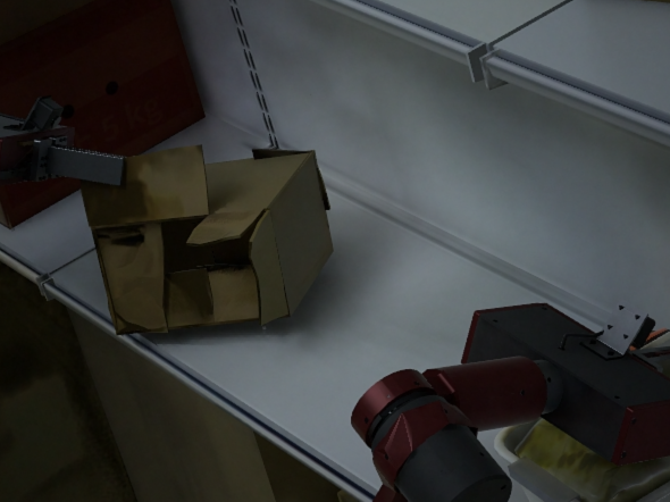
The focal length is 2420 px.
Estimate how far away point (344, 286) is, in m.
2.244
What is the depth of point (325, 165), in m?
2.437
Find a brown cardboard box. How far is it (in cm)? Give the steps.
Position in the image: (144, 232)
Edge pixels: (95, 247), (329, 229)
Span in the image = √((329 − 95)² + (247 − 229)²) = 235 px
Physical span ≈ 21.9 cm
Depth = focal length × physical span ÷ span in the image = 2420 × 21.9 ÷ 235 = 225.5 cm
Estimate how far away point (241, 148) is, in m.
2.530
